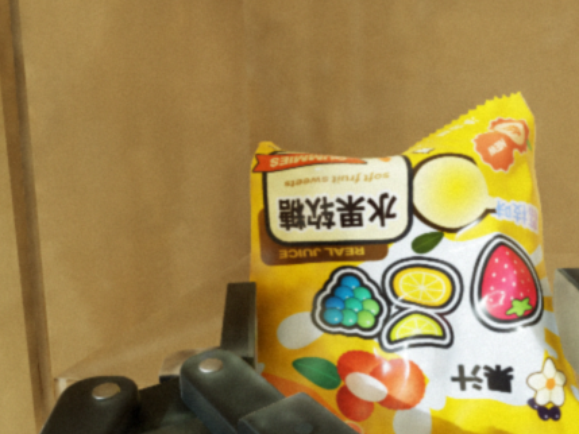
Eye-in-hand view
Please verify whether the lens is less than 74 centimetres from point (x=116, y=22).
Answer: yes
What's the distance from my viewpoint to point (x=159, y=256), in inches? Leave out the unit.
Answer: 14.6
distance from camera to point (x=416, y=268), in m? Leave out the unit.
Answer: 0.156
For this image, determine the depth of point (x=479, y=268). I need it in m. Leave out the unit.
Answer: 0.152
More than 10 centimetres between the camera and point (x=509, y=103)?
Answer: yes
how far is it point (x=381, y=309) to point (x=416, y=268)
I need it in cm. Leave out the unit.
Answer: 1.4
